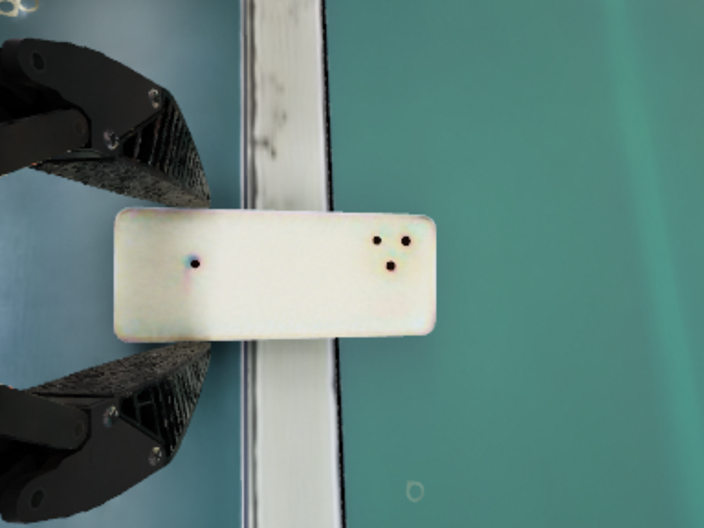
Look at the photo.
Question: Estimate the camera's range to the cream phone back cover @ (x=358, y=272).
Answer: 20.4 centimeters

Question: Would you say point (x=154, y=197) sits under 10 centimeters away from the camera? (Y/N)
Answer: N

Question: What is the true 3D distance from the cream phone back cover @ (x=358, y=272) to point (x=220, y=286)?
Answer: 5.2 centimeters

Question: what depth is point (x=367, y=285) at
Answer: 20.5 centimeters

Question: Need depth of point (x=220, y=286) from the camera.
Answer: 19.6 centimeters

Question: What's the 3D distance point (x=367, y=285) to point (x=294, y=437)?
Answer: 7.3 centimeters

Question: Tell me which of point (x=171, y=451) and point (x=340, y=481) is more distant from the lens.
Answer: point (x=340, y=481)

